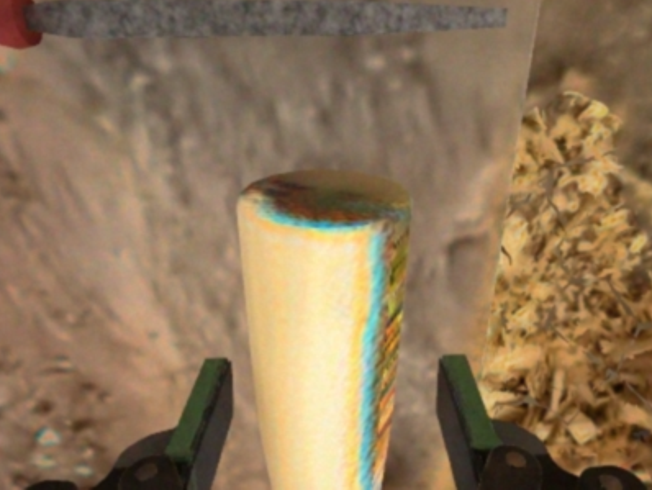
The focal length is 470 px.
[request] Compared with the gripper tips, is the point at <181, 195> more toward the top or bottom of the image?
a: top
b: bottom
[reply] a
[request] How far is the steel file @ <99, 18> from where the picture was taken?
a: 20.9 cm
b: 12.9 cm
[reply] b
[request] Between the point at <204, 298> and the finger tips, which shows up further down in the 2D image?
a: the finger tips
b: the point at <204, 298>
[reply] a
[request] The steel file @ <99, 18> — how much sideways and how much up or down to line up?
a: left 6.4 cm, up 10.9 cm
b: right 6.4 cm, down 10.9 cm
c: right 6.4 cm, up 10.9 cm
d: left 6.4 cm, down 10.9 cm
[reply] a
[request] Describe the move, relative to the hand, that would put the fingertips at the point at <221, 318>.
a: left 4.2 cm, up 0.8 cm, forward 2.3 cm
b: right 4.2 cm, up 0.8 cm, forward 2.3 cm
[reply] a
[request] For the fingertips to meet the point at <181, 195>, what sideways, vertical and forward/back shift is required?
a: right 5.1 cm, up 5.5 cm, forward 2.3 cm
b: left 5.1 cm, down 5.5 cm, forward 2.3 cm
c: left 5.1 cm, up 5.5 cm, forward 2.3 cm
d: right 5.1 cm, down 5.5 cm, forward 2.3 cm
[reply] c
